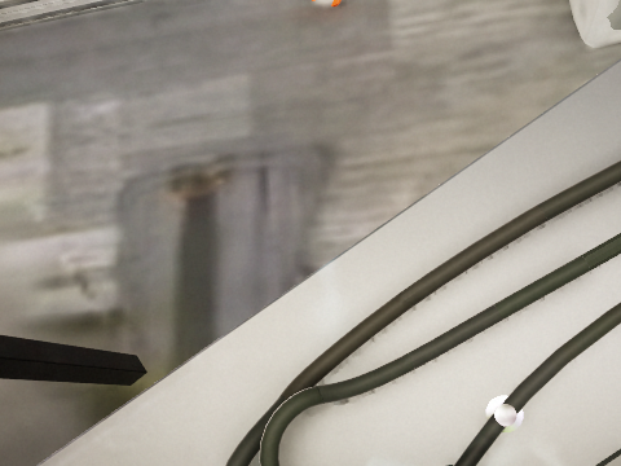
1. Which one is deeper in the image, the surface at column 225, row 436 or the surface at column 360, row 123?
surface at column 360, row 123
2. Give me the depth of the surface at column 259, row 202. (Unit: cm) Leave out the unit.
115
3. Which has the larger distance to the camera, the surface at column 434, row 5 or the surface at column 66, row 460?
surface at column 434, row 5
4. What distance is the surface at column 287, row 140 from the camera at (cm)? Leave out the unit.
117
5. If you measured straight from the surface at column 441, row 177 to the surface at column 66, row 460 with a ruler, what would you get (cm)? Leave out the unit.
85
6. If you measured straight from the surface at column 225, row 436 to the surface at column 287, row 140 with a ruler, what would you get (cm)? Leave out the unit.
88
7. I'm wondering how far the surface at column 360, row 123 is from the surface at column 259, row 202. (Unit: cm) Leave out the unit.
21
